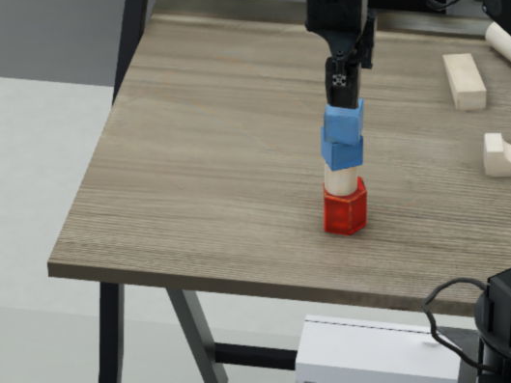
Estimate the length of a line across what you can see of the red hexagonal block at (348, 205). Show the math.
Real span ~ 3.9 cm
Endpoints: (323, 205), (366, 205)
Apparent span = 366 - 323 = 43 px
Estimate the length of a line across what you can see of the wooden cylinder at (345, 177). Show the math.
Real span ~ 2.9 cm
Endpoints: (324, 177), (357, 177)
Apparent span = 357 - 324 = 33 px
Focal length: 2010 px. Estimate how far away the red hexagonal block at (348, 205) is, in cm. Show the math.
Depth = focal length * real span / apparent span = 2010 * 3.9 / 43 = 182.3 cm
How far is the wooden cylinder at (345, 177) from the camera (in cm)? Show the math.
Depth = focal length * real span / apparent span = 2010 * 2.9 / 33 = 176.6 cm
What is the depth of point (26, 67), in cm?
328.9
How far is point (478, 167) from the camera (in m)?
1.861
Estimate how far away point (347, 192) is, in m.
1.758
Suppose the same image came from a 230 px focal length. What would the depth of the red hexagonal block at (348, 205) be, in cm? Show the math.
Depth = focal length * real span / apparent span = 230 * 3.9 / 43 = 20.9 cm
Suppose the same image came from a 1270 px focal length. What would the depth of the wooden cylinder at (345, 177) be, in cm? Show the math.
Depth = focal length * real span / apparent span = 1270 * 2.9 / 33 = 111.6 cm
